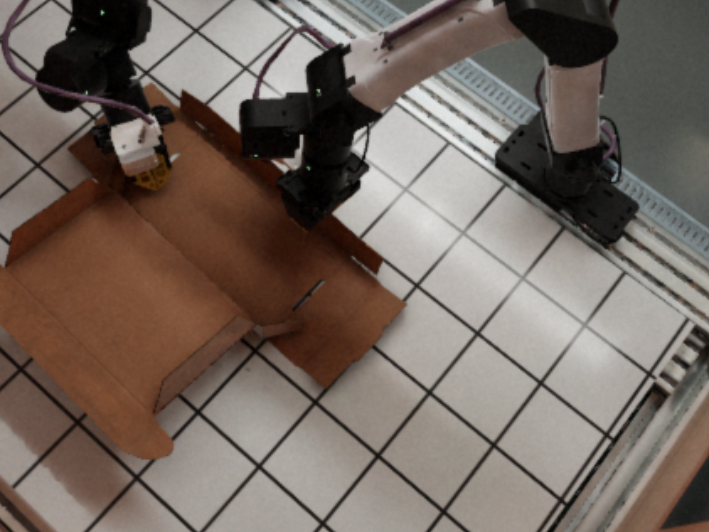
What's the z-distance of the brown cardboard box at (175, 256) from the camera, in cm?
101.5 cm, roughly.
Which is the more distant of pixel (236, 15) and pixel (322, 514)?
pixel (236, 15)
What's the additional depth of pixel (47, 236) compared with pixel (546, 49), in cm?
By about 26.7 cm.
What distance separates pixel (5, 275) from the camera, in cm?
About 98.1 cm.
Guess how far pixel (219, 169) is from the lens. Answer in cm.
About 111.9 cm from the camera.
So how far away from us is pixel (364, 426) in this picture, in cm?
Pixel (364, 426) sits about 99.5 cm away.
Compute the norm of the vector from pixel (47, 236) to pixel (364, 426). Answer in cm.
Straight line: 44.9 cm.
Pixel (236, 15) and the brown cardboard box at (175, 256): distance, in cm?
roughly 41.8 cm
